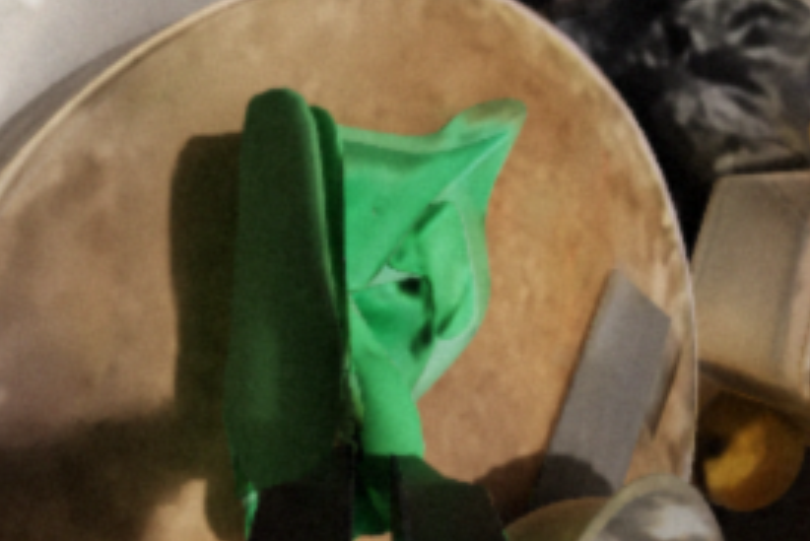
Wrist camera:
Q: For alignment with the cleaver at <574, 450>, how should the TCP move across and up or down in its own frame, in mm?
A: right by 104mm, down by 87mm
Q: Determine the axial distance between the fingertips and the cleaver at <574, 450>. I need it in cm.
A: 20.4cm
